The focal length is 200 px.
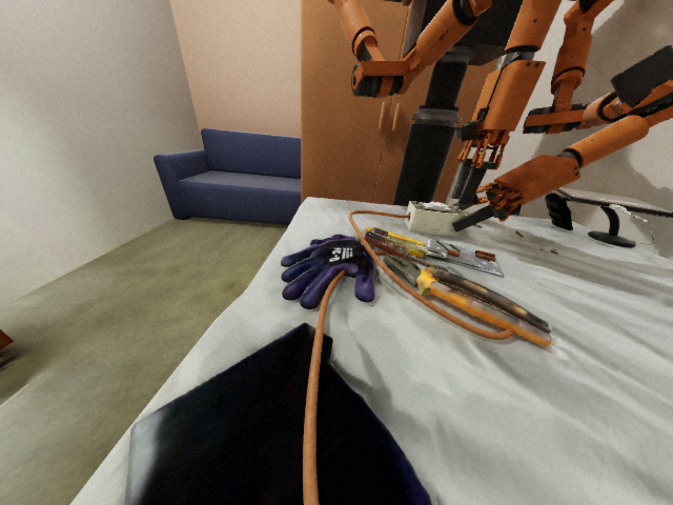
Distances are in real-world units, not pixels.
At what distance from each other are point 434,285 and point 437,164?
0.63m

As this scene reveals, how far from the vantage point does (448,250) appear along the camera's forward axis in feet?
1.14

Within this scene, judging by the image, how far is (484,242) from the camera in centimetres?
41.4

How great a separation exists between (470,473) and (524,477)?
1.31 inches

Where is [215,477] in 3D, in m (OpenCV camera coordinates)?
(-0.063, 0.116, 0.104)

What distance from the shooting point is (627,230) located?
1.743 feet

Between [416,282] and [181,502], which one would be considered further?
[416,282]

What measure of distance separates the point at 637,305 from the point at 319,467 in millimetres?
459

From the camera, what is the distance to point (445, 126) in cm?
65.3

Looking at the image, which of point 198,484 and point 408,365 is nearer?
point 198,484

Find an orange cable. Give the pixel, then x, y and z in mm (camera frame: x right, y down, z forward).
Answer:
[382, 214], at (99, -83, 433)

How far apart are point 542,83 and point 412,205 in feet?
3.10

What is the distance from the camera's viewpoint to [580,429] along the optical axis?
0.14 metres

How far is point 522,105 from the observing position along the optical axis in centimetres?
29.4

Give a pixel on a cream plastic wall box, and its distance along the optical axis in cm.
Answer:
(445, 226), 41.2 cm

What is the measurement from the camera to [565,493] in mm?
117

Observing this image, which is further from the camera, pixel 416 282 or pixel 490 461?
pixel 416 282

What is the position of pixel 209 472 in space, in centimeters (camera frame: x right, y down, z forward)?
(-6.6, 11.6, 10.5)

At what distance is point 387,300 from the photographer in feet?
0.80
